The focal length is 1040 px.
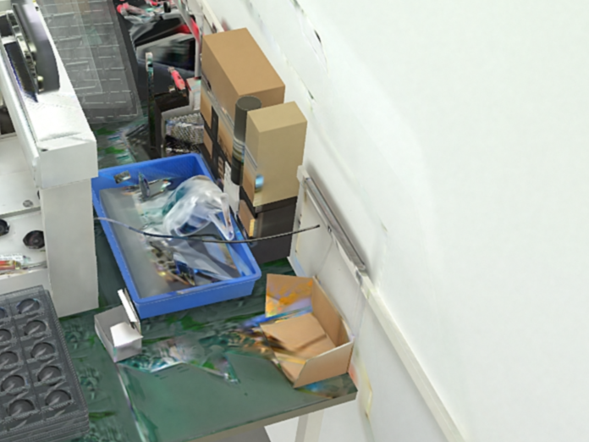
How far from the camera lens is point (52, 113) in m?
1.993

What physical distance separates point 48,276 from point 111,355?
0.213 m

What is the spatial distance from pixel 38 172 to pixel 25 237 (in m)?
0.305

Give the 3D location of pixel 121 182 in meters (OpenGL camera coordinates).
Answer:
(-0.416, 0.093, -2.494)

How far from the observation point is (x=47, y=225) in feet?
6.709

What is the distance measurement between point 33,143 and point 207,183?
55.5 cm

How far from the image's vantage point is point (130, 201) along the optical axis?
246.9cm

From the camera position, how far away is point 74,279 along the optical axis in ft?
7.157

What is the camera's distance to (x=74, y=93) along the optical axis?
2043mm

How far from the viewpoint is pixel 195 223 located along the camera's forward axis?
7.856ft

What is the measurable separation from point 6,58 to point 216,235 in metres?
0.637

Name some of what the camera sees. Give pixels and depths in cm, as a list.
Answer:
- blue bin [167,299]: 224.0 cm
- open carton [324,349]: 226.8 cm

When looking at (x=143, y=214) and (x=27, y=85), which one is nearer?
(x=27, y=85)

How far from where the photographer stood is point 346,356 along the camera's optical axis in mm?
2185

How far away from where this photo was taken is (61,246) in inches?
82.70

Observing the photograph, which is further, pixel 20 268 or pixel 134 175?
pixel 134 175

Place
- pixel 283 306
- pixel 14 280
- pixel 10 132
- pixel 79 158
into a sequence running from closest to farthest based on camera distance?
pixel 79 158
pixel 14 280
pixel 283 306
pixel 10 132

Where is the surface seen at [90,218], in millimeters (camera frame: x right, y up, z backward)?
(-409, 6, -2079)
